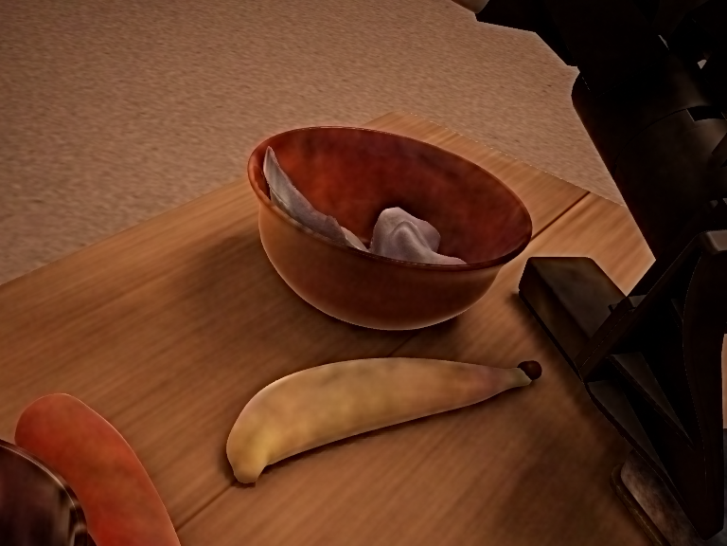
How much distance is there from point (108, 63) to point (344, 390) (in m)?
1.616

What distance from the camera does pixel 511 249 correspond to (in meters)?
0.516

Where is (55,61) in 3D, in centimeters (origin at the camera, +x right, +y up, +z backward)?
(-55.1, 37.9, -188.9)

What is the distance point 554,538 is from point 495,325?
155 mm

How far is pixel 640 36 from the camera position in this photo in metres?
0.426

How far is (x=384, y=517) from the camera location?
41.8cm

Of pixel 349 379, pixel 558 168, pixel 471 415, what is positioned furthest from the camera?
pixel 558 168

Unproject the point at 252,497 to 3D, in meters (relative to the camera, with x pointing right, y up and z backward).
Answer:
(-0.043, -0.087, -0.411)

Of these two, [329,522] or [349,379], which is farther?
[349,379]

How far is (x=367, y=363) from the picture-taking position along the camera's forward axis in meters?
0.462

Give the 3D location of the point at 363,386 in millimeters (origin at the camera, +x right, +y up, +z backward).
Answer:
(0, -48, -450)

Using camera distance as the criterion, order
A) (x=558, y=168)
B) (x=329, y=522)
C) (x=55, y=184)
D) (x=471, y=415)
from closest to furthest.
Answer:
(x=329, y=522)
(x=471, y=415)
(x=55, y=184)
(x=558, y=168)

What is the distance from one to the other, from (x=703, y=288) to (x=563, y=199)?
35.4 centimetres

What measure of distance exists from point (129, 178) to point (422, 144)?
1.055 meters

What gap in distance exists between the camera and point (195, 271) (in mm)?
541

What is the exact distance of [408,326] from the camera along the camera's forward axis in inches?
20.22

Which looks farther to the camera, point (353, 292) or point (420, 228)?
point (420, 228)

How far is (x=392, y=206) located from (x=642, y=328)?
217mm

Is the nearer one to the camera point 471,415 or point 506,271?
point 471,415

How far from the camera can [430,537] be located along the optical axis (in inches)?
16.28

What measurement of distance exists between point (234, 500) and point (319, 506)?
0.034m

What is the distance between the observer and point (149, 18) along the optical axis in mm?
2188

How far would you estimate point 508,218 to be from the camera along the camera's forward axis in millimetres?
553
